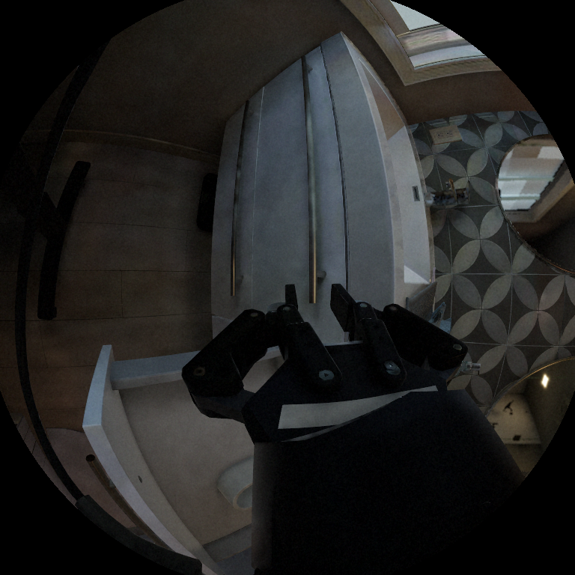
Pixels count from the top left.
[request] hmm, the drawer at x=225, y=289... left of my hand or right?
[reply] Left.
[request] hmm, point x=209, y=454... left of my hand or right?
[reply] Left.
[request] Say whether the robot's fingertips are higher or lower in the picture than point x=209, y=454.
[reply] Higher.
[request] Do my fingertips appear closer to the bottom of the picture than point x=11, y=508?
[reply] No.
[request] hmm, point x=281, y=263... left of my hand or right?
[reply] Left.
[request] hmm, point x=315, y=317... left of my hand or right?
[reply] Right.
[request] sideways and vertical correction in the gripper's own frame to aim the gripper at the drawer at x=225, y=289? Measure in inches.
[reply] Left by 6.7 inches, down by 6.1 inches.
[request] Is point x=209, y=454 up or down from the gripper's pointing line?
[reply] Down.
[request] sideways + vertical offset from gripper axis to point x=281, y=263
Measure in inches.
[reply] Left by 0.7 inches, down by 1.7 inches.
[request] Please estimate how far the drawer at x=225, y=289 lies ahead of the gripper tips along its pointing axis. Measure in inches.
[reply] 14.8 inches.
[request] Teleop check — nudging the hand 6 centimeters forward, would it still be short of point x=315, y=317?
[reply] Yes.
